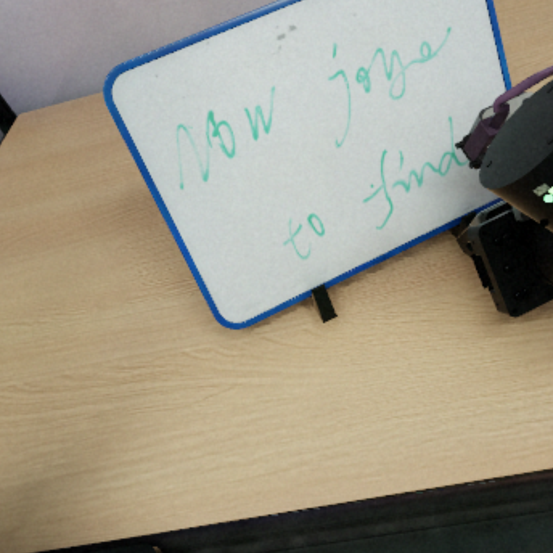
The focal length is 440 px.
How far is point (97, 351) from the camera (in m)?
0.401
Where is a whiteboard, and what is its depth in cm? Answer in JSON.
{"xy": [309, 164], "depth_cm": 33.9}
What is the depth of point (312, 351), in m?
0.353
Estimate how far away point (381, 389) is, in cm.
32.0
